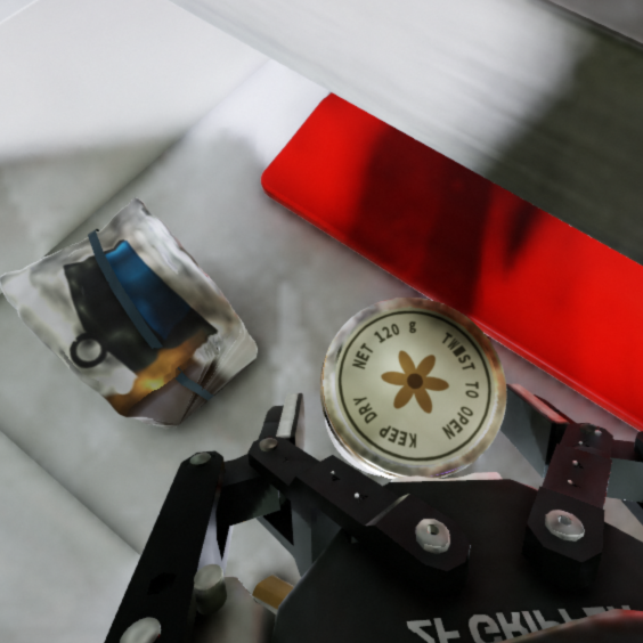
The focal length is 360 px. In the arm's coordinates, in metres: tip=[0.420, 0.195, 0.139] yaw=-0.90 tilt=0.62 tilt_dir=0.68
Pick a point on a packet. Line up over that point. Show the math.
Packet: at (119, 303)
Where the gripper would land: (381, 412)
Gap right in the image ≈ -0.131 m
Gap up in the image ≈ 0.050 m
Image right, in the arm's axes = (cos(yaw), sin(yaw)) = (cos(-0.90), sin(-0.90)) = (0.622, -0.783)
Image up, in the arm's axes = (-sin(yaw), cos(yaw)) = (0.783, 0.622)
Move = gap right · image right + gap up · image up = -0.131 · (0.622, -0.783) + 0.050 · (0.783, 0.622) = (-0.042, 0.134) m
Target = tip + move = (0.420, 0.195) + (-0.042, 0.134) = (0.378, 0.329) m
Distance to move = √((-0.042)² + 0.134²) = 0.140 m
Already lined up (within 0.02 m)? 0.140 ≥ 0.02, so no
